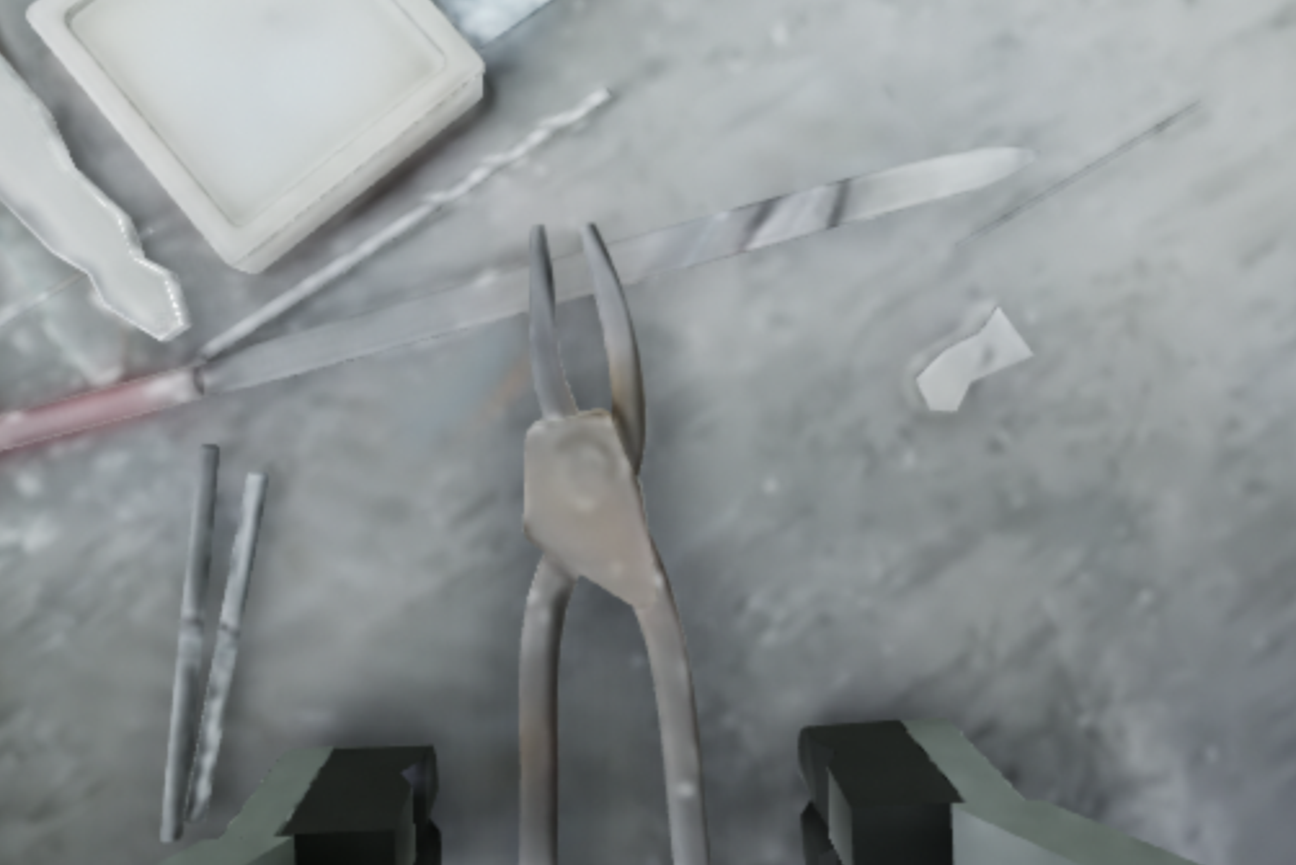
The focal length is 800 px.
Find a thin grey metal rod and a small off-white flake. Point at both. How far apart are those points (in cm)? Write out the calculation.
Thin grey metal rod: at (205, 763), depth ≈ 8.2 cm
Small off-white flake: at (969, 355), depth ≈ 8.2 cm
Gap across the image ≈ 8.9 cm
Depth gap = 8.2 − 8.2 = 0.0 cm
Total distance = √(gap across the image² + depth gap²) = √(8.9² + 0.0²) = 8.9 cm
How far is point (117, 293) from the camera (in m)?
0.081
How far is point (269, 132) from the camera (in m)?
0.076
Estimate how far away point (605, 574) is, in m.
0.077
